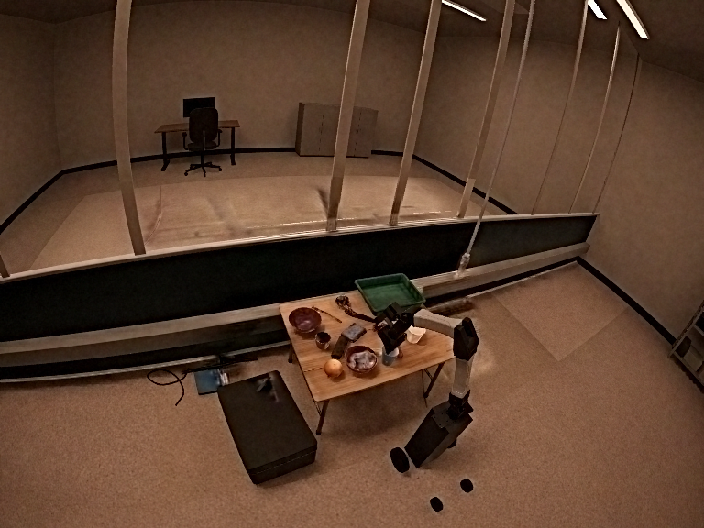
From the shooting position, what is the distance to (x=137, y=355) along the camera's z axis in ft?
4.871

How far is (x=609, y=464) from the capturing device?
1238 mm

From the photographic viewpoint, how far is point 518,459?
1.363 m

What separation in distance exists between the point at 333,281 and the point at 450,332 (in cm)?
94.9

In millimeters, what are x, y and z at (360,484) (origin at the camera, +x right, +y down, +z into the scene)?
(43, 1077, 1234)

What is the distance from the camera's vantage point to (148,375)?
151.0 cm

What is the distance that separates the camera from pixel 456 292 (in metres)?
2.557

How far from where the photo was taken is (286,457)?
110.2 cm

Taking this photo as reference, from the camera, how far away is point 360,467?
1312mm

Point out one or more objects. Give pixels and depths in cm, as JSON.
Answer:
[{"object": "black case", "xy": [253, 425], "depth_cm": 119.1}, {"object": "blue box", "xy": [207, 378], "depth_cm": 158.5}]

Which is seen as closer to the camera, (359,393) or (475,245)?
(359,393)

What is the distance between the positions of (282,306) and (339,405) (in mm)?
651

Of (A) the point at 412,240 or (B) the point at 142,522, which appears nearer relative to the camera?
(B) the point at 142,522

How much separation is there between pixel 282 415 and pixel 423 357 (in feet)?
2.375

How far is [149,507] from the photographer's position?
890 mm

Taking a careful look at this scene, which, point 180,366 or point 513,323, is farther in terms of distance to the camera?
point 513,323

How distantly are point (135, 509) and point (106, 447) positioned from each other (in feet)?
1.271

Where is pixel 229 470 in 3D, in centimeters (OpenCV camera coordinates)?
(-59.6, 100.6, 117.9)
